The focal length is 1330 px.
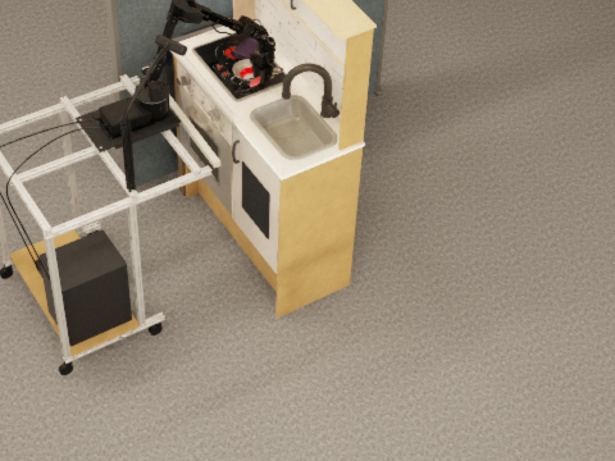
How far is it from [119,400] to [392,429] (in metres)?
0.813

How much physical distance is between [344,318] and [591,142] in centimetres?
124.1

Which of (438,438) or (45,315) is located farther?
(45,315)

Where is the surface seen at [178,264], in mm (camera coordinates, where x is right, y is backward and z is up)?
(-418, -4325, -110)

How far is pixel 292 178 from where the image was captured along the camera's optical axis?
3.756 m

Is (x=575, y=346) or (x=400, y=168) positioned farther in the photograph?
(x=400, y=168)

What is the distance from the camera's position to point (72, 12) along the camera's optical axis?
5.178 m

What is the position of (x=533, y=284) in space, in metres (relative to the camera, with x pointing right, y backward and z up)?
(0.739, -4.322, -0.178)

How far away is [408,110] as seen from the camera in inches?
191.75

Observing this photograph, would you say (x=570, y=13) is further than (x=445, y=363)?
Yes

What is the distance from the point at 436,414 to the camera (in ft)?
13.003

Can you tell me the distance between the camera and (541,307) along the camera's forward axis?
13.968 feet

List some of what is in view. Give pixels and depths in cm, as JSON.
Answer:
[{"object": "tap spout", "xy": [311, 67], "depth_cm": 374.6}, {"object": "white door", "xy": [246, 173], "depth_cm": 394.0}]

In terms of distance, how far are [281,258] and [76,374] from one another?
0.710 meters

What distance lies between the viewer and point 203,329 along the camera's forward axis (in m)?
4.148

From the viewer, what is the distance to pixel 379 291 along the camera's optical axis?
4280mm

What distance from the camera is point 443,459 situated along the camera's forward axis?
3.857 meters

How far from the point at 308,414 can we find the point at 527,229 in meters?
1.070
